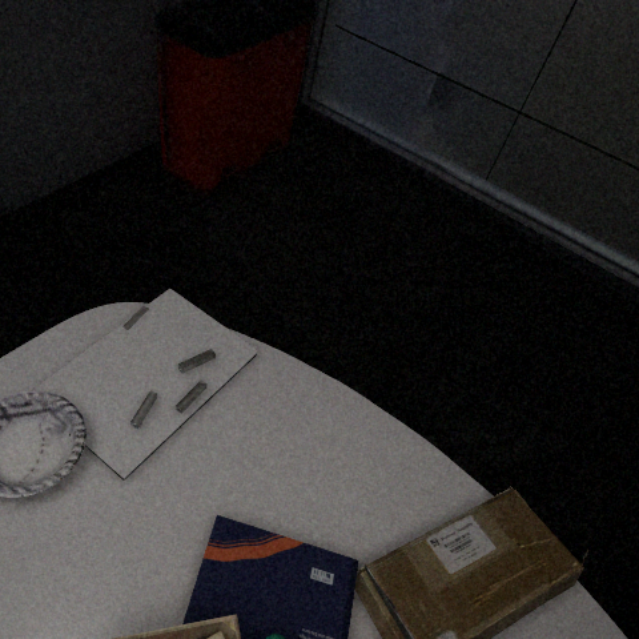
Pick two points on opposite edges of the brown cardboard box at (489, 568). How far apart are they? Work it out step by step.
Actual size ≈ 25.9 cm
Opposite edges: (376, 629), (553, 534)
Apparent size = √((553 - 376)² + (629 - 534)²) = 201 px
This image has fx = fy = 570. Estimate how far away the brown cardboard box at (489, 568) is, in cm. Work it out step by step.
Distance = focal length × actual size / apparent size = 570 × 25.9 / 201 = 73.4 cm
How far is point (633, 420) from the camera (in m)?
1.889
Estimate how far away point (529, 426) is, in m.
1.826
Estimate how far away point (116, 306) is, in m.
0.968
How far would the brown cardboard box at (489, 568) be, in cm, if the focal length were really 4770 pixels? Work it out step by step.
Distance = focal length × actual size / apparent size = 4770 × 25.9 / 201 = 614.6 cm
